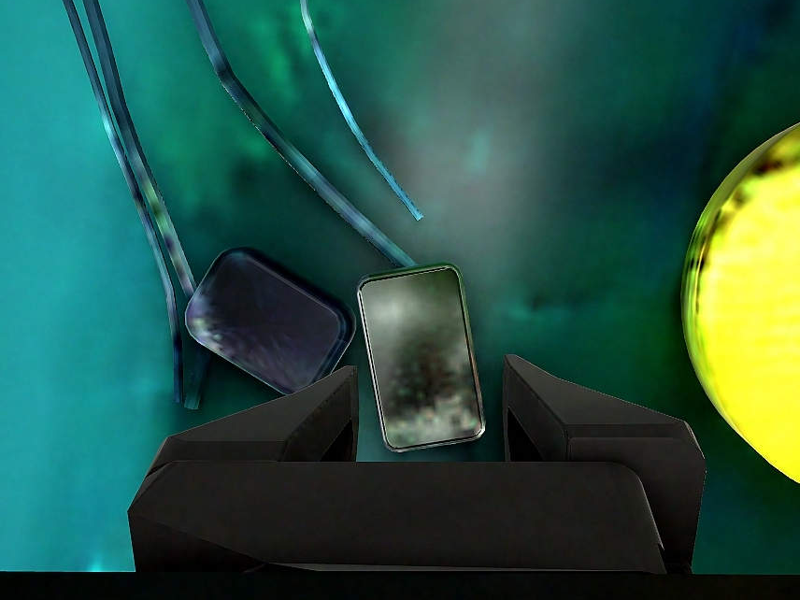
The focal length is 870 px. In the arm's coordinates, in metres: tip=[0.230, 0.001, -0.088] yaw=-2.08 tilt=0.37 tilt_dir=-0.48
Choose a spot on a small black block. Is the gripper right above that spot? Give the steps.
Small black block: at (252, 290)
Where the gripper would land: (430, 382)
Offset right in the image ≈ -0.042 m
Offset up in the image ≈ 0.021 m
Image right, in the arm's axes = (cos(yaw), sin(yaw)) = (cos(-2.08), sin(-2.08)) = (-0.487, -0.873)
Image up, in the arm's axes = (-sin(yaw), cos(yaw)) = (0.873, -0.487)
Move = offset right · image right + offset up · image up = -0.042 · (-0.487, -0.873) + 0.021 · (0.873, -0.487) = (0.039, 0.026) m
Target = tip + move = (0.230, 0.001) + (0.039, 0.026) = (0.269, 0.027) m
Length of the move = √(0.039² + 0.026²) = 0.047 m
Lined up (within 0.02 m)? 0.047 ≥ 0.02, so no
